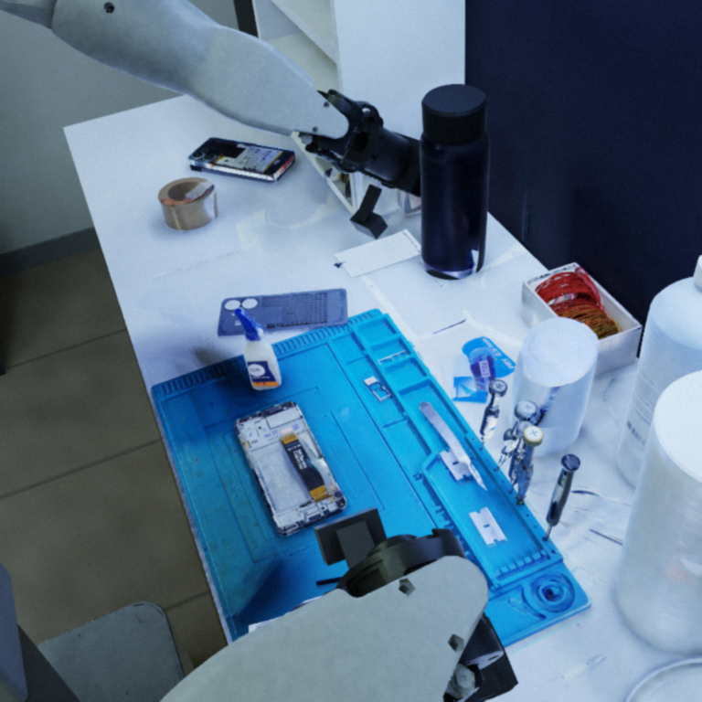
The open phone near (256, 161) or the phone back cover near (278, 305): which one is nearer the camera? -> The phone back cover is closer.
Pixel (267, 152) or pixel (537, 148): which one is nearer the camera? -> Pixel (537, 148) is closer.
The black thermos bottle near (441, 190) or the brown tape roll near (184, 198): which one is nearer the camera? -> The black thermos bottle is closer.
